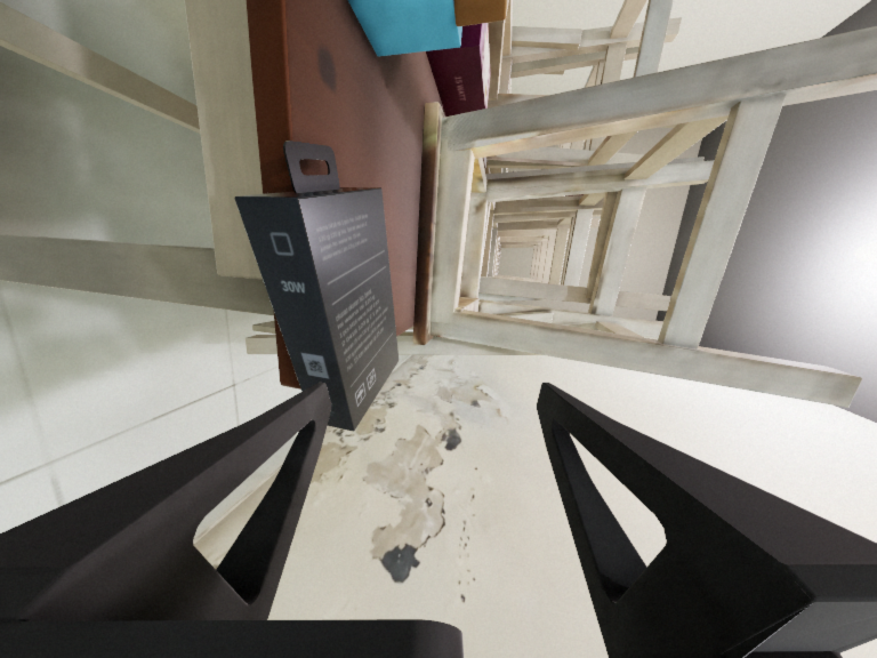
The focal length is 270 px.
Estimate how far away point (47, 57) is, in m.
0.427
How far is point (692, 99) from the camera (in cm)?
28.8
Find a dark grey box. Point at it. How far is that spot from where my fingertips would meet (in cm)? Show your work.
Where the fingertips would meet: pixel (434, 395), depth: about 11.3 cm
Dark grey box: pixel (318, 301), depth: about 14.8 cm
Ahead = object depth - fingertip depth = 14.8 - 11.3 = 3.5 cm
Right of the fingertips: about -6.4 cm
Down from the fingertips: about -4.2 cm
Total distance = sqrt(ahead^2 + right^2 + down^2) = sqrt(3.5^2 + (-6.4)^2 + (-4.2)^2) = 8.4 cm
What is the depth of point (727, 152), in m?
0.291
